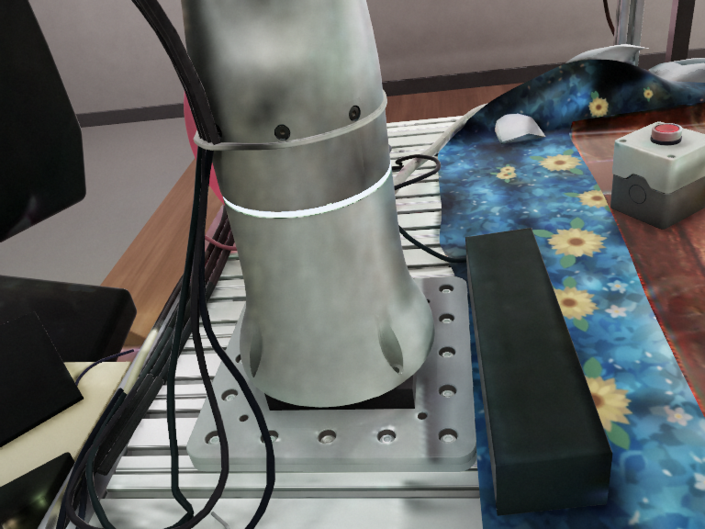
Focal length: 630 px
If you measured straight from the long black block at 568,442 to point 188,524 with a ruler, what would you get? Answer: about 9.8 inches
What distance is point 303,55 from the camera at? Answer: about 14.2 inches
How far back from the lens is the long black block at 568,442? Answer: about 15.6 inches
